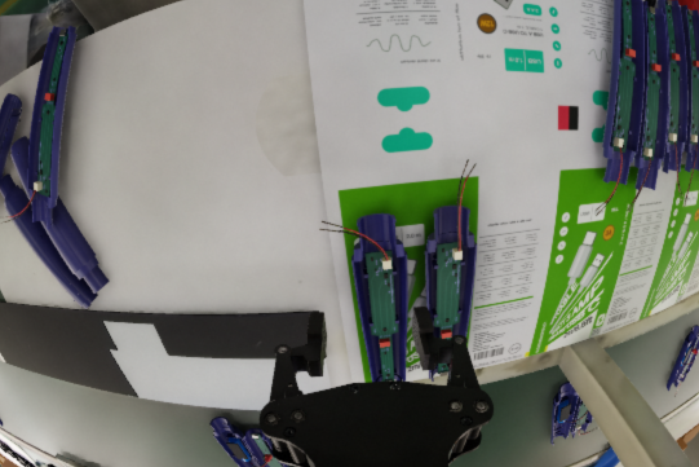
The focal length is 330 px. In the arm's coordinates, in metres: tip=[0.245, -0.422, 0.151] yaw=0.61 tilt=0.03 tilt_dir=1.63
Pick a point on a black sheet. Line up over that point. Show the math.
Black sheet: at (76, 349)
Going straight down, the gripper lands at: (362, 263)
Offset right in the image ≈ -0.355 m
Offset up in the image ≈ -0.120 m
Image right, in the arm's axes = (cos(yaw), sin(yaw)) = (cos(0.61), sin(0.61)) = (0.820, 0.573)
Image up, in the arm's axes = (-sin(yaw), cos(yaw)) = (-0.573, 0.820)
Move = offset right · image right + offset up · image up = -0.355 · (0.820, 0.573) + (-0.120) · (-0.573, 0.820) = (-0.222, -0.302) m
New position = tip + move = (0.245, -0.422) + (-0.222, -0.302) = (0.023, -0.724) m
Length of the move = √((-0.222)² + (-0.302)²) = 0.375 m
Lined up before moving (within 0.02 m)? 0.375 ≥ 0.02, so no
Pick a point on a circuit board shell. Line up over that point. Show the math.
Circuit board shell: at (448, 274)
Going straight down, the gripper lands at: (362, 263)
Offset right in the image ≈ 0.064 m
Offset up in the image ≈ -0.011 m
Image right, in the arm's axes = (cos(yaw), sin(yaw)) = (cos(0.61), sin(0.61)) = (0.820, 0.573)
Image up, in the arm's axes = (-sin(yaw), cos(yaw)) = (-0.573, 0.820)
Move = offset right · image right + offset up · image up = 0.064 · (0.820, 0.573) + (-0.011) · (-0.573, 0.820) = (0.059, 0.028) m
New position = tip + move = (0.245, -0.422) + (0.059, 0.028) = (0.304, -0.394) m
Length of the move = √(0.059² + 0.028²) = 0.065 m
Lined up before moving (within 0.02 m)? 0.065 ≥ 0.02, so no
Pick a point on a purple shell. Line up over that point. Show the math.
Purple shell: at (60, 51)
Going straight down, the gripper lands at: (362, 263)
Offset right in the image ≈ -0.234 m
Offset up in the image ≈ 0.190 m
Image right, in the arm's axes = (cos(yaw), sin(yaw)) = (cos(0.61), sin(0.61)) = (0.820, 0.573)
Image up, in the arm's axes = (-sin(yaw), cos(yaw)) = (-0.573, 0.820)
Move = offset right · image right + offset up · image up = -0.234 · (0.820, 0.573) + 0.190 · (-0.573, 0.820) = (-0.301, 0.022) m
New position = tip + move = (0.245, -0.422) + (-0.301, 0.022) = (-0.056, -0.400) m
Length of the move = √((-0.301)² + 0.022²) = 0.302 m
Lined up before moving (within 0.02 m)? 0.302 ≥ 0.02, so no
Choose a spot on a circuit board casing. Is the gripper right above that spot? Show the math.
Circuit board casing: at (653, 100)
Going straight down, the gripper lands at: (362, 263)
Offset right in the image ≈ 0.254 m
Offset up in the image ≈ 0.137 m
Image right, in the arm's axes = (cos(yaw), sin(yaw)) = (cos(0.61), sin(0.61)) = (0.820, 0.573)
Image up, in the arm's axes = (-sin(yaw), cos(yaw)) = (-0.573, 0.820)
Move = offset right · image right + offset up · image up = 0.254 · (0.820, 0.573) + 0.137 · (-0.573, 0.820) = (0.130, 0.258) m
New position = tip + move = (0.245, -0.422) + (0.130, 0.258) = (0.375, -0.164) m
Length of the move = √(0.130² + 0.258²) = 0.289 m
Lined up (within 0.02 m)? 0.289 ≥ 0.02, so no
